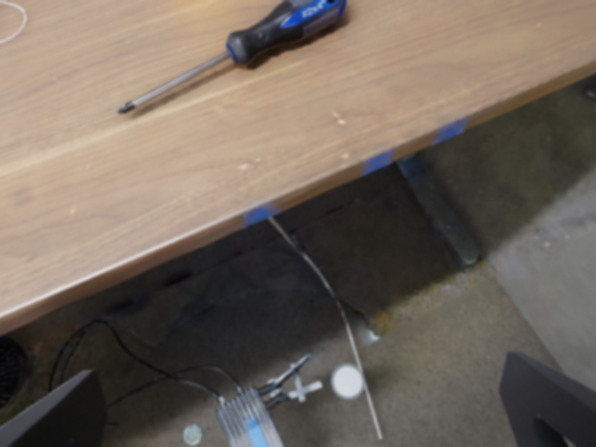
How far back from the lens is the point at (x=228, y=274)? I need it in centimeters. Answer in JSON.
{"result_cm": 120.5}

If you stretched a string from the point at (x=228, y=274) straight to the point at (x=384, y=268), how long would it be? I need it in centimeters. Answer in JSON.
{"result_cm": 43.6}

So how far away from us is the point at (x=490, y=287) in this picture? I need it in centimeters. Answer in JSON.
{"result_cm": 117.8}

Please identify which of the point at (x=249, y=418) and the point at (x=459, y=423) is nearest the camera. Answer in JSON.
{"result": "point at (x=249, y=418)"}

Give me the depth of the point at (x=401, y=118). I need it in centimeters. Answer in JSON.
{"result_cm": 34.1}

Determine the distance from the point at (x=249, y=418) to the point at (x=401, y=118). I need it in centimeters. Answer in JSON.
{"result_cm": 56.2}

